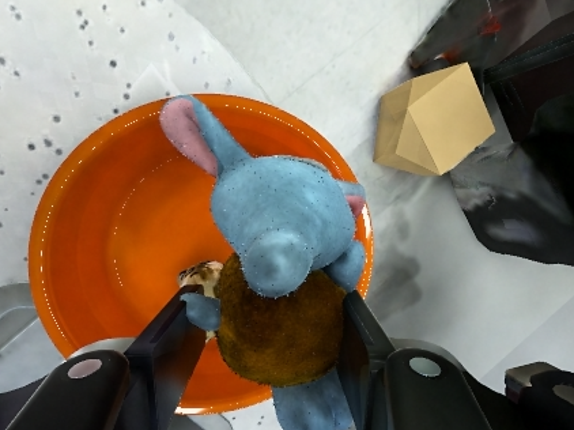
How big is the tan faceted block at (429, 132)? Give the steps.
Physical size ≈ 23.1 cm
Edge pixels: (408, 81), (445, 172)
Apparent size = sqrt((445 - 408)^2 + (172 - 81)^2) = 98 px
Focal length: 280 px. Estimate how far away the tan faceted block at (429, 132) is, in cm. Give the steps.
Depth = focal length * physical size / apparent size = 280 * 23.1 / 98 = 66.0 cm
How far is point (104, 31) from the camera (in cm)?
14.4
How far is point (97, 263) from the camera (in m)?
0.15
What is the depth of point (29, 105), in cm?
14.3
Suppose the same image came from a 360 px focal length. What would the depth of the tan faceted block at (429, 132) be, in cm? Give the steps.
Depth = focal length * physical size / apparent size = 360 * 23.1 / 98 = 84.9 cm
